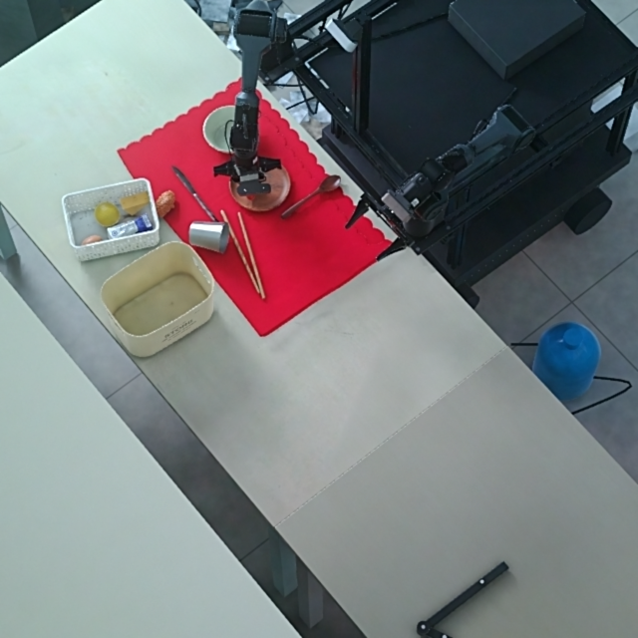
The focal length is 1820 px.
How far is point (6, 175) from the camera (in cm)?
447.3
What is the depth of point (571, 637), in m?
3.987
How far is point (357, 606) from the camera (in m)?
4.019
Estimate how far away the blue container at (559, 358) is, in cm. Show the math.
Physical size ≈ 16.8 cm
Edges: (536, 351), (596, 370)
Apparent size = √((596 − 536)² + (370 − 351)²) = 63 px
Depth = focal length × physical size / apparent size = 1820 × 16.8 / 63 = 485.3 cm
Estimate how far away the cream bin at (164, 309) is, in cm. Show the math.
Physical size ≈ 20.9 cm
Edges: (136, 260), (183, 335)
Apparent size = √((183 − 136)² + (335 − 260)²) = 89 px
Depth = focal length × physical size / apparent size = 1820 × 20.9 / 89 = 427.4 cm
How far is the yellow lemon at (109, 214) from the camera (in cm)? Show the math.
Physical size ≈ 5.9 cm
Edges: (94, 214), (119, 214)
Apparent size = 119 − 94 = 25 px
Depth = focal length × physical size / apparent size = 1820 × 5.9 / 25 = 429.5 cm
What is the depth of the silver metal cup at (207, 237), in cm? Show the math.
Physical size ≈ 10.4 cm
Edges: (188, 237), (229, 237)
Apparent size = 229 − 188 = 41 px
Depth = focal length × physical size / apparent size = 1820 × 10.4 / 41 = 461.7 cm
